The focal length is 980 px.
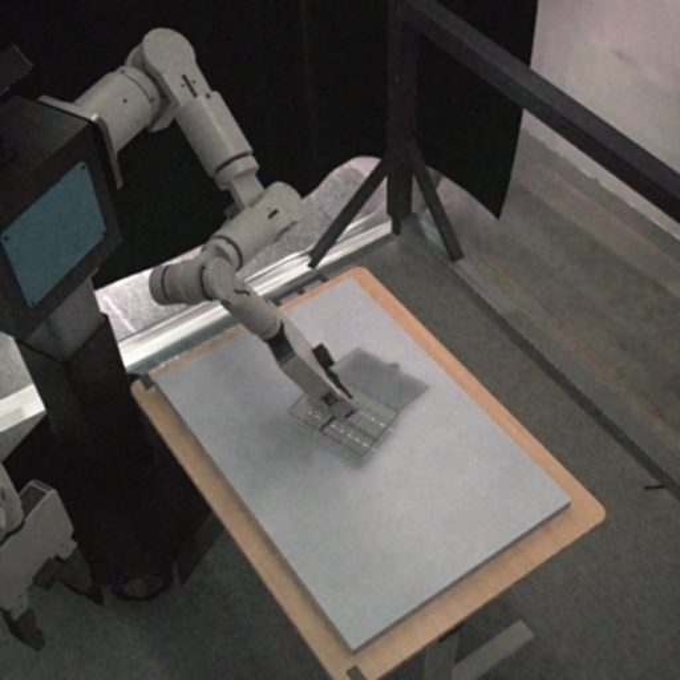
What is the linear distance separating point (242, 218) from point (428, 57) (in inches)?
63.35

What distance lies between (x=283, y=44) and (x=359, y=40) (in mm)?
331

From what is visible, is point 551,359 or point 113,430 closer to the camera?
point 113,430

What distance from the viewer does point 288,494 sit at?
1.84m

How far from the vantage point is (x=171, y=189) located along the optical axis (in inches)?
115.41

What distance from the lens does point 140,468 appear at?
2287 millimetres

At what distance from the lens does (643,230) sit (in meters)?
3.12

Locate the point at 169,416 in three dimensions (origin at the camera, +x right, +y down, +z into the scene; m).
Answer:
(-0.346, 0.155, 1.996)

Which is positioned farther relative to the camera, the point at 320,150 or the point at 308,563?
the point at 320,150

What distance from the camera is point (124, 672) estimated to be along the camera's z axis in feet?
7.48

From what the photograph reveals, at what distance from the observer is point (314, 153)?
3200mm

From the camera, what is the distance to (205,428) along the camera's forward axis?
6.364ft

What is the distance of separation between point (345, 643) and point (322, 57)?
193.0cm

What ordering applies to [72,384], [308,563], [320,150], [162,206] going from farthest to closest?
[320,150] → [162,206] → [72,384] → [308,563]

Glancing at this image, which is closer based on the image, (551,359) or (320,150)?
(551,359)

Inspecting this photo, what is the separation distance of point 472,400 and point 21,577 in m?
0.93

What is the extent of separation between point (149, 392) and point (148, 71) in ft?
2.11

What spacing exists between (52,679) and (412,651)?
3.366 ft

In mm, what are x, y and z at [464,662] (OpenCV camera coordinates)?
(282, 732, 2235)

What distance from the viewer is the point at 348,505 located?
1820mm

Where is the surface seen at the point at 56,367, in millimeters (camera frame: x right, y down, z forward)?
(-548, 53, 1903)

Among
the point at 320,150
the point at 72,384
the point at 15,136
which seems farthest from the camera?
the point at 320,150

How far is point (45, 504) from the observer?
4.659ft
